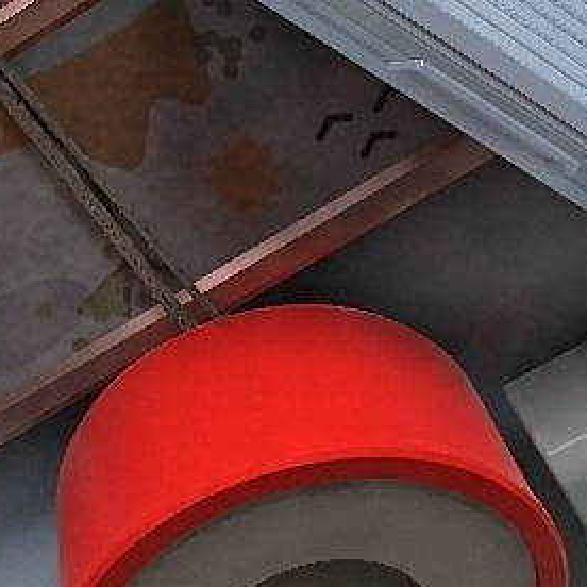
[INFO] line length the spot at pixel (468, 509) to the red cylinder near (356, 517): 0.011 m
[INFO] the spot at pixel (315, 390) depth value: 0.100 m
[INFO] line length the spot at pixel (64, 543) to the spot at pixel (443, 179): 0.054 m
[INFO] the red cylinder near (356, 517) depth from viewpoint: 0.099 m
